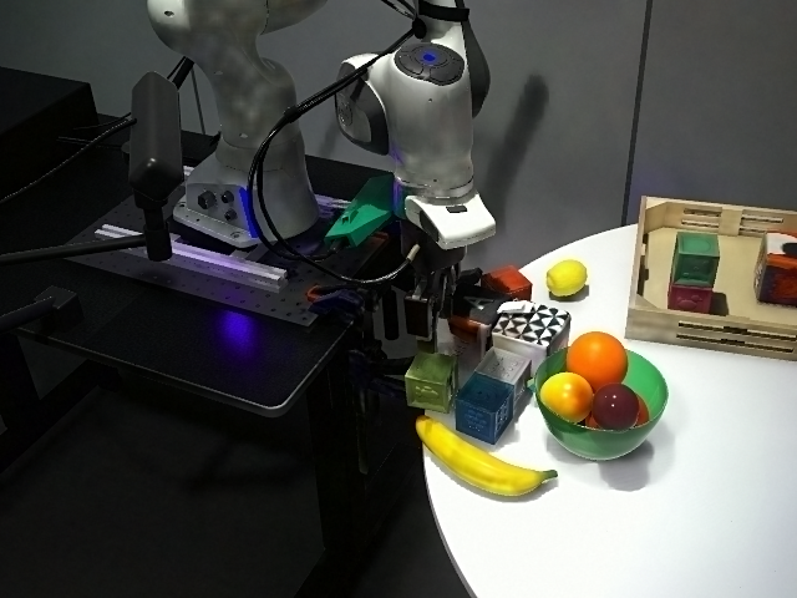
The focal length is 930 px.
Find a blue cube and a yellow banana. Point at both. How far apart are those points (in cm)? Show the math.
Blue cube: at (480, 406), depth ≈ 109.2 cm
Yellow banana: at (485, 466), depth ≈ 104.2 cm
Offset across the image ≈ 6.1 cm
Depth offset = 109.2 − 104.2 = 5.0 cm
Distance = √(offset across the image² + depth offset²) = √(6.1² + 5.0²) = 7.9 cm
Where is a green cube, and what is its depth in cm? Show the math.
Position in the image: (425, 375)
Edge pixels: (426, 409), (437, 352)
Size in the image = √((437 − 426)² + (409 − 352)²) = 58 px
Actual size ≈ 7.3 cm
Depth = focal length × actual size / size in the image = 930 × 7.3 / 58 = 117.1 cm
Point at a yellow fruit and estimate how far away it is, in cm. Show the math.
Position in the image: (569, 270)
Edge pixels: (546, 284), (586, 271)
Size in the image = √((586 − 546)² + (284 − 271)²) = 42 px
Actual size ≈ 5.9 cm
Depth = focal length × actual size / size in the image = 930 × 5.9 / 42 = 130.6 cm
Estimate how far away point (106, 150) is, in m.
1.718
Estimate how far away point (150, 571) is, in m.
1.884
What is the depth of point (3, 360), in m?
1.941
